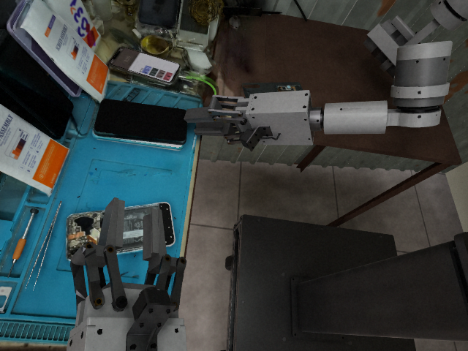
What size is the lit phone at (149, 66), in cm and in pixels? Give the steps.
Physical size: about 14.2 cm
Opposite edges: (113, 55), (177, 75)
Apparent size = sqrt((177 - 113)^2 + (75 - 55)^2) = 67 px
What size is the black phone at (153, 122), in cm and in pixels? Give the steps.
Physical size: about 16.0 cm
Opposite edges: (96, 116), (187, 126)
Apparent size = sqrt((187 - 96)^2 + (126 - 116)^2) = 92 px
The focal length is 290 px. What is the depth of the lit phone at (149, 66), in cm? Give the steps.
Depth = focal length * physical size / apparent size = 290 * 14.2 / 67 = 61.5 cm
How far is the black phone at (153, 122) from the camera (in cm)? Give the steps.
Depth = focal length * physical size / apparent size = 290 * 16.0 / 92 = 50.4 cm
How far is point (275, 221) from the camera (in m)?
1.042
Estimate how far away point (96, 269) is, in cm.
25.4
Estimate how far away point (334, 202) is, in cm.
165.3
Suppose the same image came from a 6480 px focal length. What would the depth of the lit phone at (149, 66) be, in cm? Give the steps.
Depth = focal length * physical size / apparent size = 6480 * 14.2 / 67 = 1373.4 cm
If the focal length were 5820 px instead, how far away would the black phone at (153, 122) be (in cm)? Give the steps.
Depth = focal length * physical size / apparent size = 5820 * 16.0 / 92 = 1012.2 cm
